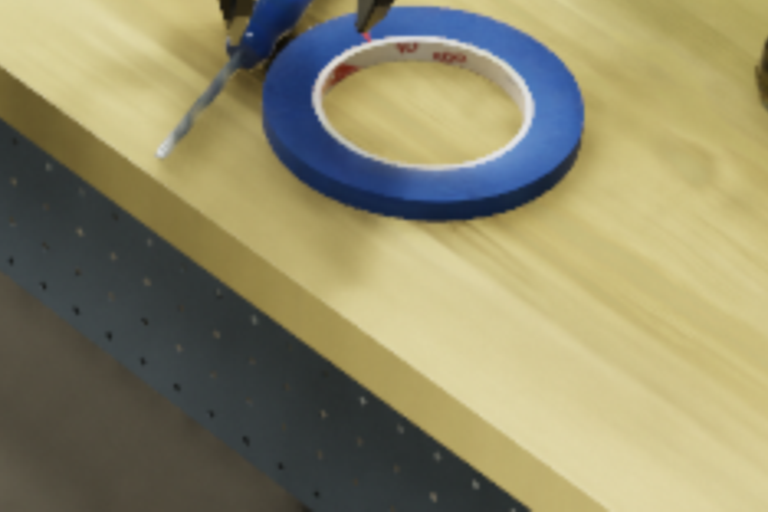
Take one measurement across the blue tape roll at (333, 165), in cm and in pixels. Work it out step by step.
Actual span ≈ 12.1 cm
Edge pixels: (263, 114), (584, 114)
Span in the image = 584 - 263 = 321 px
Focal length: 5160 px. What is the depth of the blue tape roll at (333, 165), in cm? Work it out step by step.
Distance from the camera = focal length · actual span / span in the image = 5160 · 12.1 / 321 = 194.5 cm
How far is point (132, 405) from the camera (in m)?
2.706
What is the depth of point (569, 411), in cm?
181.3
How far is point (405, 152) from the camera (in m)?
1.927
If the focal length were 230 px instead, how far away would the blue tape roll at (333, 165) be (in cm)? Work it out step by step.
Distance from the camera = focal length · actual span / span in the image = 230 · 12.1 / 321 = 8.7 cm
